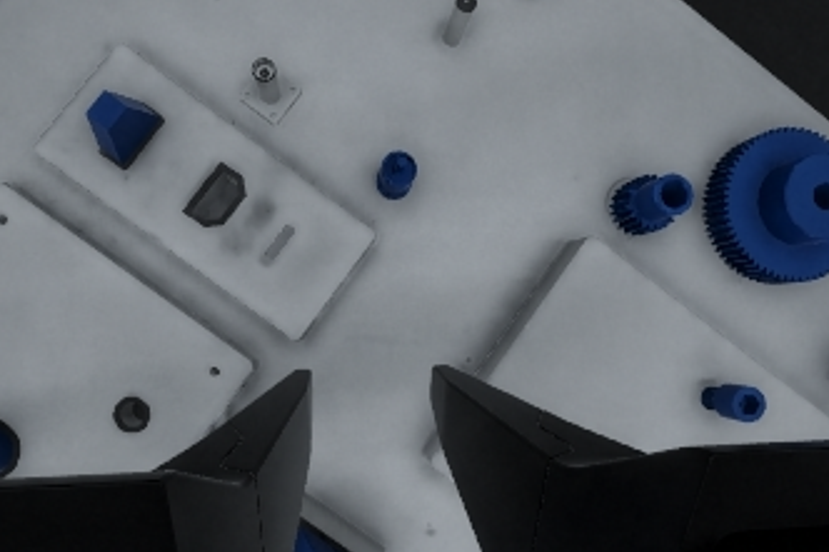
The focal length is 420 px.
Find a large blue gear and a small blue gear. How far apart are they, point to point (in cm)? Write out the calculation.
Large blue gear: at (802, 211), depth ≈ 15.7 cm
Small blue gear: at (637, 198), depth ≈ 16.1 cm
Gap across the image ≈ 5.9 cm
Depth gap = 16.1 - 15.7 = 0.4 cm
Total distance = sqrt(gap across the image^2 + depth gap^2) = sqrt(5.9^2 + 0.4^2) = 5.9 cm
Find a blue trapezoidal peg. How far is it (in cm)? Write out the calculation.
Location: (126, 126)
Edges: (100, 144), (135, 100)
Size in pixels = sqrt((135 - 100)^2 + (144 - 100)^2) = 56 px
Physical size ≈ 1.9 cm
Distance = focal length * physical size / size in pixels = 420 * 1.9 / 56 = 14.2 cm
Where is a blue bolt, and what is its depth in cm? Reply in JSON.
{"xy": [722, 398], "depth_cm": 14.9}
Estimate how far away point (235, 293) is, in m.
0.153
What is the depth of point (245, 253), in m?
0.153
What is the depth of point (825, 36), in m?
0.191
